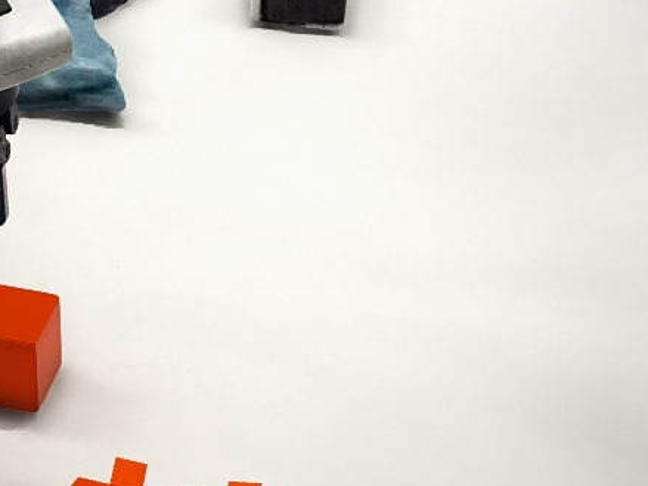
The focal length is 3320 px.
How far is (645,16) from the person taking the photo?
88.05 inches

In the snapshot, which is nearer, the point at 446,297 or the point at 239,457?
the point at 239,457

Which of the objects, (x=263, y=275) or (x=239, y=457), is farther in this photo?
(x=263, y=275)

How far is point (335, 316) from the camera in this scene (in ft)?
6.429

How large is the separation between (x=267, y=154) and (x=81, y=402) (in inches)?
10.73

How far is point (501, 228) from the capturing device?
203.6 centimetres

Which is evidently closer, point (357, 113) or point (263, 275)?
point (263, 275)

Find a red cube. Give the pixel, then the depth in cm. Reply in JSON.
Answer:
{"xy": [2, 355], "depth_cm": 185.8}

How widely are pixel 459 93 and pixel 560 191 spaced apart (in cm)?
12.2

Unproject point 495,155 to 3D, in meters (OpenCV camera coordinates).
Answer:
(0.108, -0.055, 2.099)

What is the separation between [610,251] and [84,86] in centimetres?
35.3

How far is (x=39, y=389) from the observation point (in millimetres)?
1871

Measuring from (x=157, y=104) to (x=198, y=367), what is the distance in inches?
10.78

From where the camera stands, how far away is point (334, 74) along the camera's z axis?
2.169 m

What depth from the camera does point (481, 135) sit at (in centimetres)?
211.7

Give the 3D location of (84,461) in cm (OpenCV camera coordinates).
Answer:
(-13.3, 12.2, 184.6)

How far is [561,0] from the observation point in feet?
7.383

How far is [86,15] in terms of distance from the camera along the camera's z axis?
2157 millimetres
